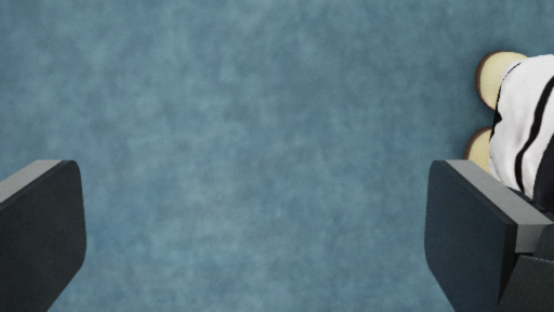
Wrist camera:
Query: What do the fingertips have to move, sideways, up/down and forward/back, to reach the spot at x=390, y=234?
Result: 8.0 cm right, 10.7 cm down, 24.6 cm forward
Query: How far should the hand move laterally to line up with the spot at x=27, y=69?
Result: 14.2 cm left
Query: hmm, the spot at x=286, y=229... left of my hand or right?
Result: right
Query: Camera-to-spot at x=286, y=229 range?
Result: 36.9 cm
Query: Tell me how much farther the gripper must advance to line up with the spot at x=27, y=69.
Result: 22.7 cm
